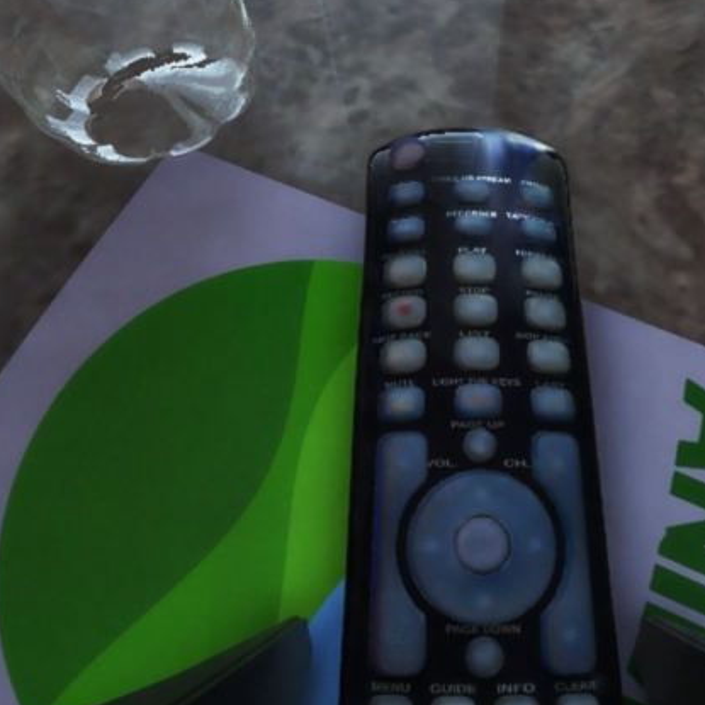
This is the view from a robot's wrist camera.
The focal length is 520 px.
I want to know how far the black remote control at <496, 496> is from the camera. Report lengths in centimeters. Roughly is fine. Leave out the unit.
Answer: 9
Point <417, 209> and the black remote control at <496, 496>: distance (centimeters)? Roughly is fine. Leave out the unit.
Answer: 6
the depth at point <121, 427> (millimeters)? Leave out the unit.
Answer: 132
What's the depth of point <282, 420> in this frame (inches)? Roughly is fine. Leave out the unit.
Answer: 5
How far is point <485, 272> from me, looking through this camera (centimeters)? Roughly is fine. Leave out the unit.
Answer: 11
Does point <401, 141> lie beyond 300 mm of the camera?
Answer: no
